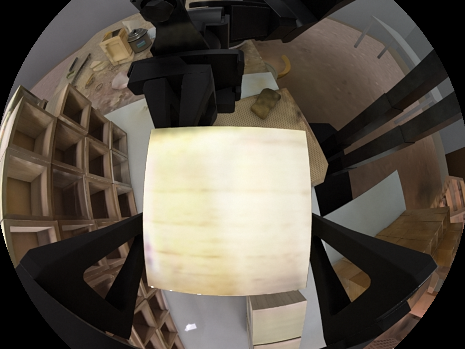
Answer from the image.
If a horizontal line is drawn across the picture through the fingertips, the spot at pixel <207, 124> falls above it.
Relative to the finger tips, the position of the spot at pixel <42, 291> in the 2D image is lower.
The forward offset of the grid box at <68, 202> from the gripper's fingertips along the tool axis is 8.7 cm.
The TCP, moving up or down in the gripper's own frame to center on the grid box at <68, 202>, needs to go 7.0 cm down.
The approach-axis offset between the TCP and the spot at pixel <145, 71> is 5.1 cm.
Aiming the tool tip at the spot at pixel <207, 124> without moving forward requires 2.0 cm to the left and 4.7 cm up.
